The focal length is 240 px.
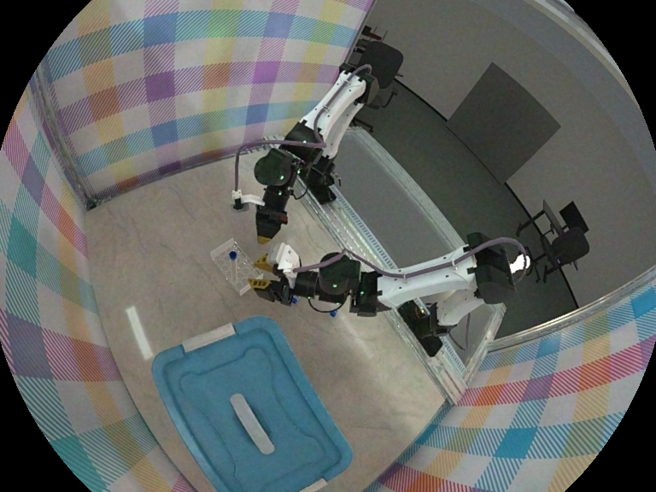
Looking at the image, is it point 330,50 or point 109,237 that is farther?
point 330,50

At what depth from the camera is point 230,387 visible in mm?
300

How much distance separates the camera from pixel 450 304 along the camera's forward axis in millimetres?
475

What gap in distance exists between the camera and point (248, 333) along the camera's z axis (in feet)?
1.172

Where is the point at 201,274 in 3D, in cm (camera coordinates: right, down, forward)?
(-32.6, 7.4, 54.2)

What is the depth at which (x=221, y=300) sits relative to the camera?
0.532 meters

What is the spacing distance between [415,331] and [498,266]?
385 millimetres

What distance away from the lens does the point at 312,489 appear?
241mm

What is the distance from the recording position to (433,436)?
0.505 m

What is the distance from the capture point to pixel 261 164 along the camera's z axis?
41.1 centimetres

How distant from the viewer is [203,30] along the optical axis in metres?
0.370

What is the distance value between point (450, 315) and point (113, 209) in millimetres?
997

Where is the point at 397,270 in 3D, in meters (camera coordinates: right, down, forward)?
(0.127, 0.044, 0.414)

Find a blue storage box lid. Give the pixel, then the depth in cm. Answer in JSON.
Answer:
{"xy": [227, 412], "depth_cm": 27.8}

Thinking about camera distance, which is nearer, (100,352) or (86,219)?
(100,352)

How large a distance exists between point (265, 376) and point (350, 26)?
105.1 centimetres

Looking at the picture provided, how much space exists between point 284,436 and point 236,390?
10.8cm

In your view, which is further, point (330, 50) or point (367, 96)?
point (330, 50)
